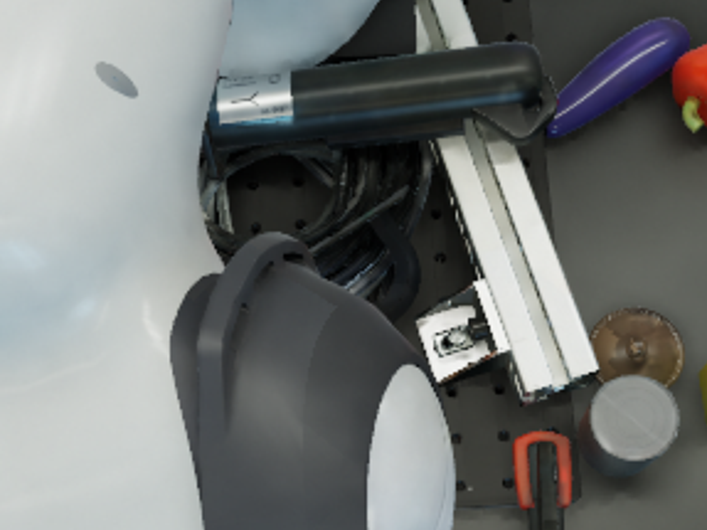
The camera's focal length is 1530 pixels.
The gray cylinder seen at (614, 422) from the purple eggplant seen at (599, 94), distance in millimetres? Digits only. 195
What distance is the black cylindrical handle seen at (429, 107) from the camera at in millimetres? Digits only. 804
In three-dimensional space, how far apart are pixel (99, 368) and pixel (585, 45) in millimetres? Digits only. 565
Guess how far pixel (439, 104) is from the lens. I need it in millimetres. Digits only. 803
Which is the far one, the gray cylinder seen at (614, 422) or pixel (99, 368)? gray cylinder seen at (614, 422)
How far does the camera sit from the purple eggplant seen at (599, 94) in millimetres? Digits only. 869
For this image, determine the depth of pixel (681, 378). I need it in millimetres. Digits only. 847
